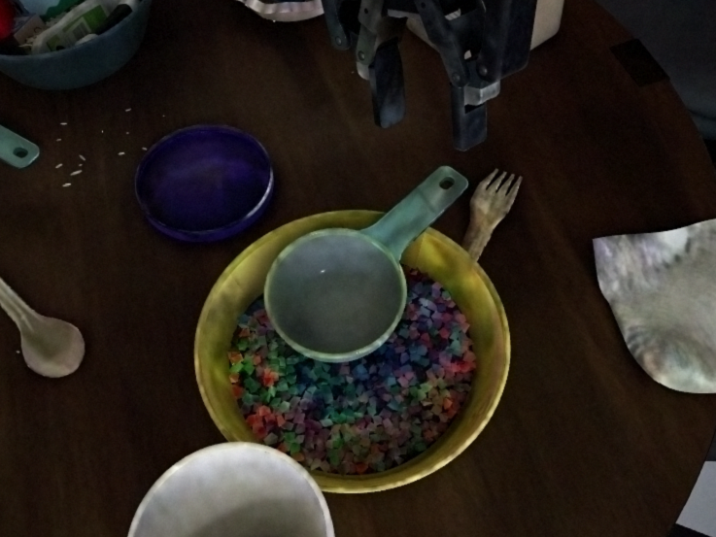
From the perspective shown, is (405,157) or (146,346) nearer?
(146,346)

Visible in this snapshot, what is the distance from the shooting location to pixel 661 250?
1.831 ft

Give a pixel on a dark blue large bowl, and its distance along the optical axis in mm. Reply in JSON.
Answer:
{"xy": [81, 70], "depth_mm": 638}

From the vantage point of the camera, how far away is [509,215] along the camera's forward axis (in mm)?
586

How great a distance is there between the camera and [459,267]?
1.628ft

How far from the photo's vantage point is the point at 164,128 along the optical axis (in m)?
0.647

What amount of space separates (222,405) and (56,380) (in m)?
0.140

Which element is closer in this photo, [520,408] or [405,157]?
[520,408]

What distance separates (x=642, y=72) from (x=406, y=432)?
365 millimetres

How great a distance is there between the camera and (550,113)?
0.636 metres

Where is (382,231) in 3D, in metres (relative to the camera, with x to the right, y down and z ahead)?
(0.014, -0.022, 0.494)

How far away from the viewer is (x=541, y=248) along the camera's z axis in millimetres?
569

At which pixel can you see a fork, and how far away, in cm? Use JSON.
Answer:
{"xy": [487, 210], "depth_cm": 57.5}

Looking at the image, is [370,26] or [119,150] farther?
[119,150]

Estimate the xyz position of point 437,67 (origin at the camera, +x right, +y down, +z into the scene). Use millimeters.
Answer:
(64, -162, 668)

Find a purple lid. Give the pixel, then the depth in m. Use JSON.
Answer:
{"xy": [234, 169], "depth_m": 0.617}

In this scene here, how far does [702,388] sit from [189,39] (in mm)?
484

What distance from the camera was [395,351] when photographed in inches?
19.37

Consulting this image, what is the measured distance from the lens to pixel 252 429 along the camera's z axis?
1.533 feet

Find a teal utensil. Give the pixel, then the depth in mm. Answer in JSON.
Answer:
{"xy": [314, 277], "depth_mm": 513}

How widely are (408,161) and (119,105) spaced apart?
0.239m
